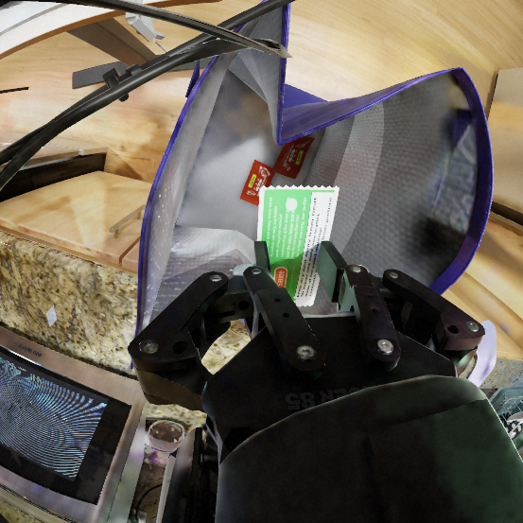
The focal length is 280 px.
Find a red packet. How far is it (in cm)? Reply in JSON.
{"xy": [256, 180], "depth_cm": 49.6}
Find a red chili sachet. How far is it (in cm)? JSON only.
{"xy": [289, 162], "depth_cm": 48.3}
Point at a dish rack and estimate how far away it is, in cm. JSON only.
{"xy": [514, 392], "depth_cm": 52.8}
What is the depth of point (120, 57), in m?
0.663
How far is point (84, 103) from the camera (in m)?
0.064
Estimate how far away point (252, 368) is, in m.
0.078
